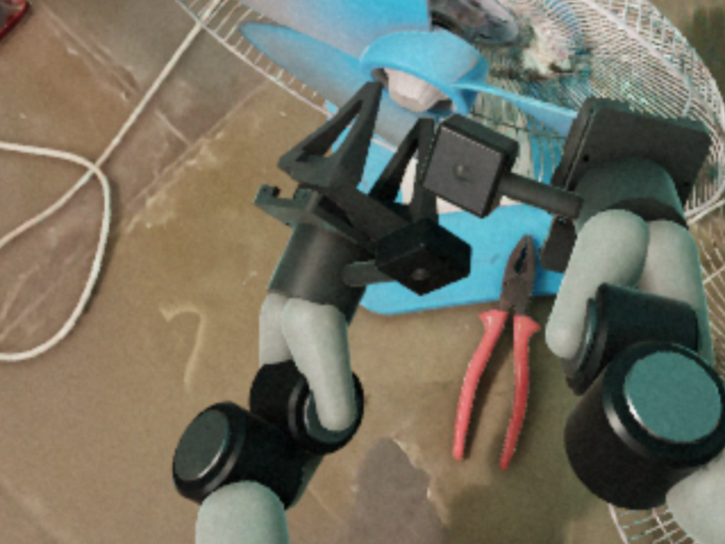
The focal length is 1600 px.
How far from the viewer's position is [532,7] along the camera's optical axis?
0.972 meters

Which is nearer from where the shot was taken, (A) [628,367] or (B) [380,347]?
(A) [628,367]

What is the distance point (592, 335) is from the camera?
2.513ft

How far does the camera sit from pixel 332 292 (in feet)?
3.185

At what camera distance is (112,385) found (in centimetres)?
131.4

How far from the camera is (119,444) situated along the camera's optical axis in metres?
1.298

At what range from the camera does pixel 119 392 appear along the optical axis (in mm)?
1312

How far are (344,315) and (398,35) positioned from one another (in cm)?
17.8

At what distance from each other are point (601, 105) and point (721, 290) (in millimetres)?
535

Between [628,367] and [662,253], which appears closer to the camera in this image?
[628,367]

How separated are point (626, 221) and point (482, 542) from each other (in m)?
0.526

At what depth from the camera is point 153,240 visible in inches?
53.35

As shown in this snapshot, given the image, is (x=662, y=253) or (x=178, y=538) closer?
(x=662, y=253)

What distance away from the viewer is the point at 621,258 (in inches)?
31.08

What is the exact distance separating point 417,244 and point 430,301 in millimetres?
410

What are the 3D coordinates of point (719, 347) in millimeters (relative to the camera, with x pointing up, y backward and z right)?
(-62, -1311, 294)

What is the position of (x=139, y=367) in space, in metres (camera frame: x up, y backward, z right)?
(-0.079, -1.319, -0.183)

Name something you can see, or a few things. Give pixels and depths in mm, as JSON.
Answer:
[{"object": "white back wire guard", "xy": [510, 30], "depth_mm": 1035}, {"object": "red handled pliers", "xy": [517, 285], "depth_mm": 1297}]
